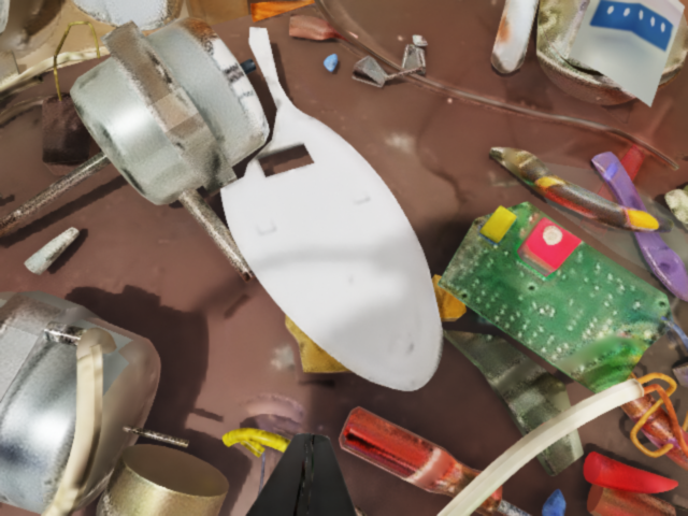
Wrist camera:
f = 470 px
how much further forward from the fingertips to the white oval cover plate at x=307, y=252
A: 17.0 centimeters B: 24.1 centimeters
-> A
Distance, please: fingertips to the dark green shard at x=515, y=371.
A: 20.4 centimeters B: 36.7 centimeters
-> A
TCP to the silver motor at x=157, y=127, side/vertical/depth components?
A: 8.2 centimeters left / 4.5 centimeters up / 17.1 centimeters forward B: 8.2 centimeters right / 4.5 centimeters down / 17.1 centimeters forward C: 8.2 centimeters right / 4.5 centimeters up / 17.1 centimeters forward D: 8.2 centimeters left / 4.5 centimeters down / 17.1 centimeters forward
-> A
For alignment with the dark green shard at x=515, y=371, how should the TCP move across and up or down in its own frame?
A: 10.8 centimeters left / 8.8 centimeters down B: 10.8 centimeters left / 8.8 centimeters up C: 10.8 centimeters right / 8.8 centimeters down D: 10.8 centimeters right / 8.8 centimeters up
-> C
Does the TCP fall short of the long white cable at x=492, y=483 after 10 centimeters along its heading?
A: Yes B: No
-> B
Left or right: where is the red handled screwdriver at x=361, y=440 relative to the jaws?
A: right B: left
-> A
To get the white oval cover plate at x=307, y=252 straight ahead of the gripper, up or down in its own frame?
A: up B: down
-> B
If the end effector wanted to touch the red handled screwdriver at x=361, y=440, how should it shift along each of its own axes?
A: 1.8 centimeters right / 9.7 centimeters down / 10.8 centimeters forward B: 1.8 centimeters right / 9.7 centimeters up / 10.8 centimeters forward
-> A
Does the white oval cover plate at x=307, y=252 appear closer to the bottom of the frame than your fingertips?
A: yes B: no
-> B
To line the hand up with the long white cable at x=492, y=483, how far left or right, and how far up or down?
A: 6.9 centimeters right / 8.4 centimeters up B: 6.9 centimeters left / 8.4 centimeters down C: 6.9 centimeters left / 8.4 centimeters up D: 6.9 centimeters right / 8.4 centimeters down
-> D
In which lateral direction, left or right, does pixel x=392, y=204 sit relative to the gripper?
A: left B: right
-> B
